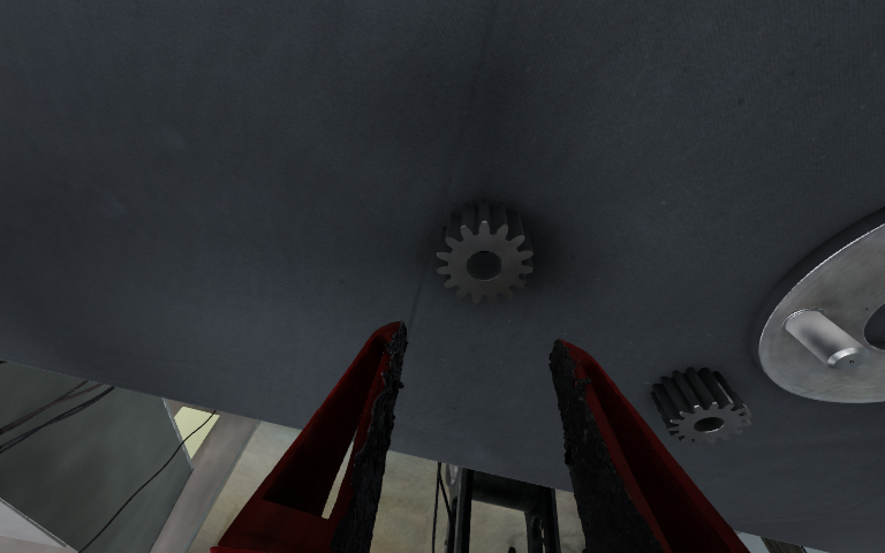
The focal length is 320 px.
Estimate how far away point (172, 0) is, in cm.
11.8
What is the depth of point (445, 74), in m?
0.122
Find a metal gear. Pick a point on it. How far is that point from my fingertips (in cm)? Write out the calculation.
Where the fingertips would meet: at (477, 349), depth ≈ 10.2 cm
Metal gear: at (516, 262), depth ≈ 13.7 cm
Forward = object depth - fingertip depth = 13.7 - 10.2 = 3.5 cm
Right of the fingertips ≈ 2.1 cm
Down from the fingertips ≈ -2.9 cm
Total distance = √(forward² + right² + down²) = √(3.5² + 2.1² + (-2.9)²) = 5.0 cm
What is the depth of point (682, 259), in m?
0.156
